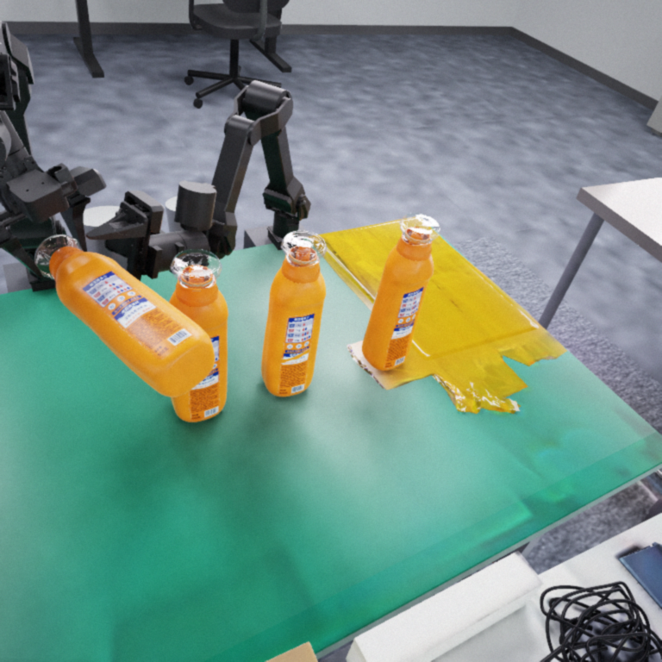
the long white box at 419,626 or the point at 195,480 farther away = the point at 195,480
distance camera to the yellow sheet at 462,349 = 45.2 inches
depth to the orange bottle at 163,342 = 25.6 inches
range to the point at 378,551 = 32.0 inches
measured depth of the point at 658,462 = 39.6 inches
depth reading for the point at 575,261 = 73.0 inches
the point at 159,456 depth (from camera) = 34.4 inches
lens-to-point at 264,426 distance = 37.1 inches
